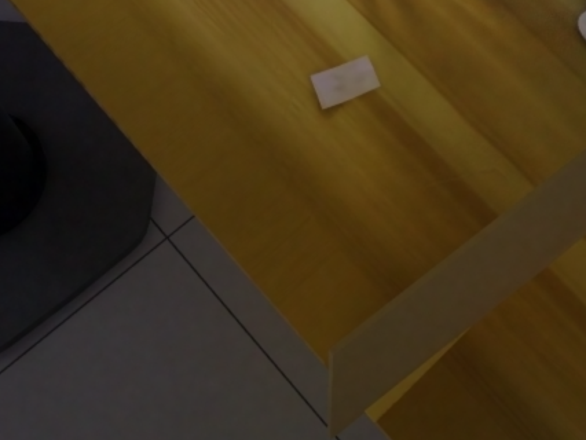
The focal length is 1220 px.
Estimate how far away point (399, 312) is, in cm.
69.7
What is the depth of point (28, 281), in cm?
181.7
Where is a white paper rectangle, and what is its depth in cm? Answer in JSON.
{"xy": [326, 87], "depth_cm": 117.8}
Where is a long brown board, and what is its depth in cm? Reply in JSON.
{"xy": [378, 344], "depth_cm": 74.8}
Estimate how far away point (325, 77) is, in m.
1.18
